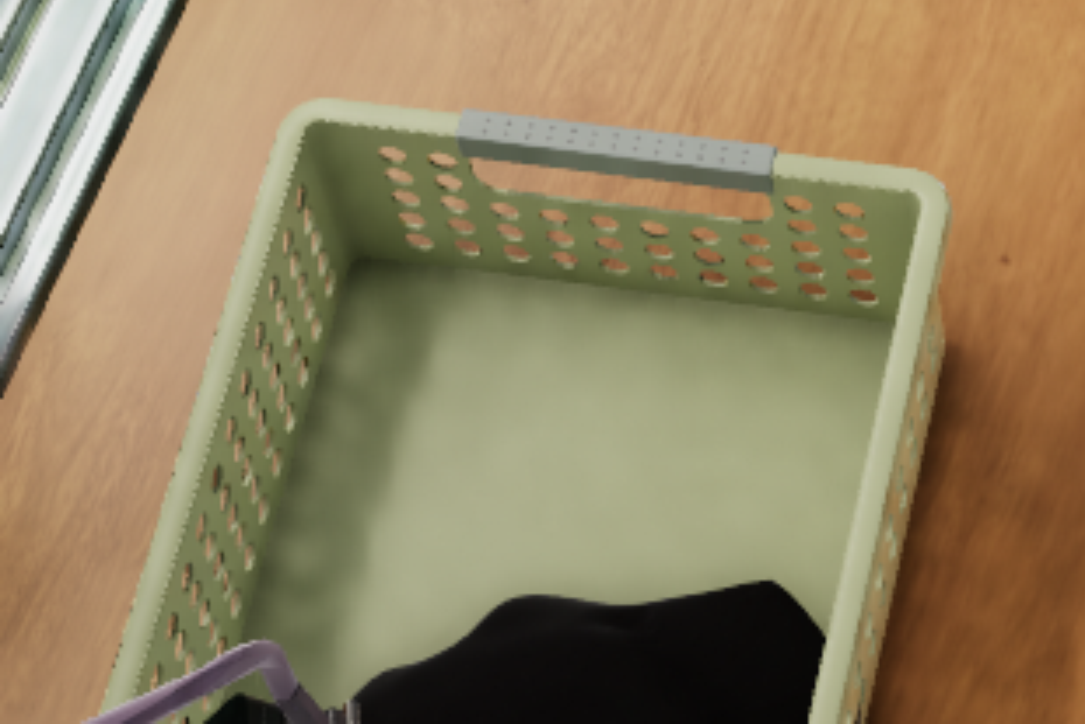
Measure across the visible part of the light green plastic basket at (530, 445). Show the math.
Actual span ≈ 21.3 cm
Opposite edges: (196, 399), (913, 486)
Span in pixels = √((913 − 196)² + (486 − 399)²) = 722 px
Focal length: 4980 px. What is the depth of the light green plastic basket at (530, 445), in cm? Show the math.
Depth = focal length × actual span / span in pixels = 4980 × 21.3 / 722 = 146.9 cm
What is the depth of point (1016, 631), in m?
1.478
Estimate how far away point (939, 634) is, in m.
1.479
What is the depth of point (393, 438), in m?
1.531
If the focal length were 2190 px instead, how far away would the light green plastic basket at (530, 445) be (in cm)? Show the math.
Depth = focal length × actual span / span in pixels = 2190 × 21.3 / 722 = 64.6 cm
